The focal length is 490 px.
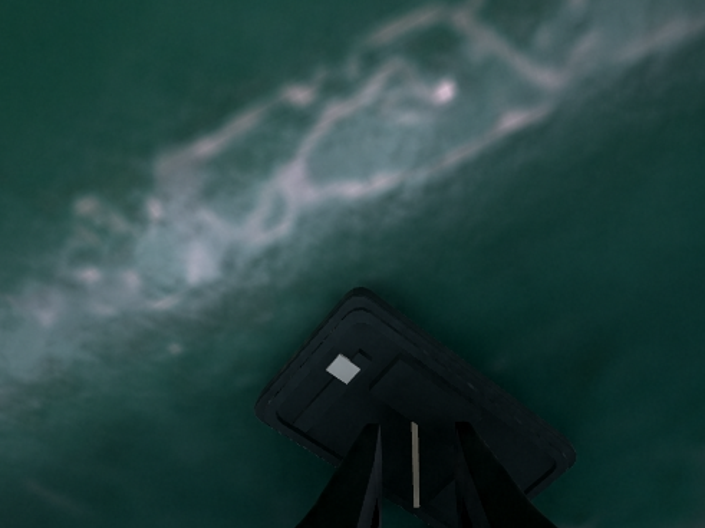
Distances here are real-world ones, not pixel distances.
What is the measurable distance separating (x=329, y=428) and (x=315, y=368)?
1.6 centimetres

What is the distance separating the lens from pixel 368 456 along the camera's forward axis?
8.6 cm

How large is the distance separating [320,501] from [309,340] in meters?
0.04

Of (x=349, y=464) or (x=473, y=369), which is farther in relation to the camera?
(x=473, y=369)

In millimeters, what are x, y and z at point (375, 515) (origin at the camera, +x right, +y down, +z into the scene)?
(4, 49, 93)

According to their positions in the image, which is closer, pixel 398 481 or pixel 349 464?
pixel 349 464

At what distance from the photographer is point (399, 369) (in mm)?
101

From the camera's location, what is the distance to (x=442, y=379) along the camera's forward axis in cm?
10.4

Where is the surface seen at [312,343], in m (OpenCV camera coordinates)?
(-0.008, 0.017, 0.104)

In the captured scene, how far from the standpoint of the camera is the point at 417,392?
10.2 centimetres

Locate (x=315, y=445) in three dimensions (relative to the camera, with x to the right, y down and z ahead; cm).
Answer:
(-0.8, 4.1, 11.1)

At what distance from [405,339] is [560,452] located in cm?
4.7

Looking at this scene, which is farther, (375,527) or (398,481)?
(398,481)

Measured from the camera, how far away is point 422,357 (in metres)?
0.10

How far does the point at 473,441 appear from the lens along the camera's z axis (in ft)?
0.29

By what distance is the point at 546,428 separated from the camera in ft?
0.35

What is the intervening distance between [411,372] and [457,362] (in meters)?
0.01

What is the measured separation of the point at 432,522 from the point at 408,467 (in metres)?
0.02

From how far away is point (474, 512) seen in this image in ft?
0.25

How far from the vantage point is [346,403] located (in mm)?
108

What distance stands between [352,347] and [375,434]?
0.060 ft
